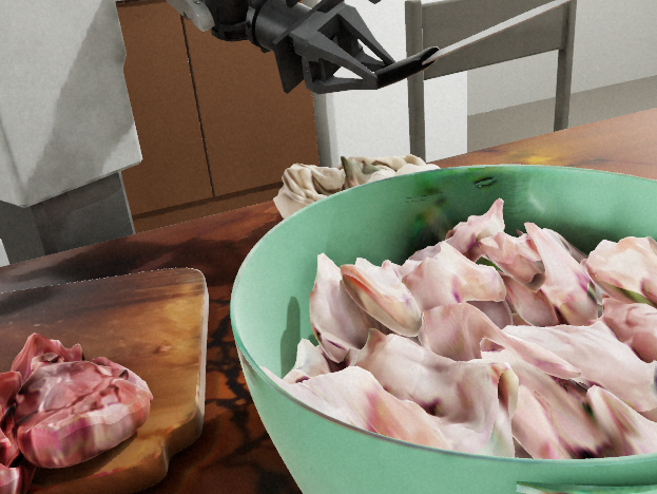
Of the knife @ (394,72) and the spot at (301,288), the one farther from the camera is the knife @ (394,72).
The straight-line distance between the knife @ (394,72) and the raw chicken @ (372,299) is 0.32 meters.
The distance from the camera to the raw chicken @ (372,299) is 0.35 meters.
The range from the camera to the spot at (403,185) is 0.45 meters.
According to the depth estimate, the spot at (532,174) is 0.45 meters from the camera.
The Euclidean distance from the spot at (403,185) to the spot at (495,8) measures 0.99 meters.
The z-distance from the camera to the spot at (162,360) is 0.48 meters.
